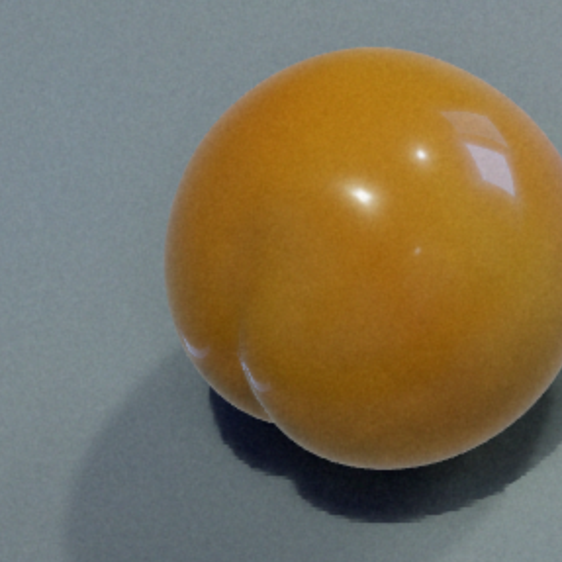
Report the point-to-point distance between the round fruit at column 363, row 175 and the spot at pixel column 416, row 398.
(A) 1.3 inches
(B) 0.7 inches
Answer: (A)
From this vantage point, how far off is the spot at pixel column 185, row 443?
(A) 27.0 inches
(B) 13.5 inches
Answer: (A)
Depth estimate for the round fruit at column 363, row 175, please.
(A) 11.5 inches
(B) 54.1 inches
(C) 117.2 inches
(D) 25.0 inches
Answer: (D)
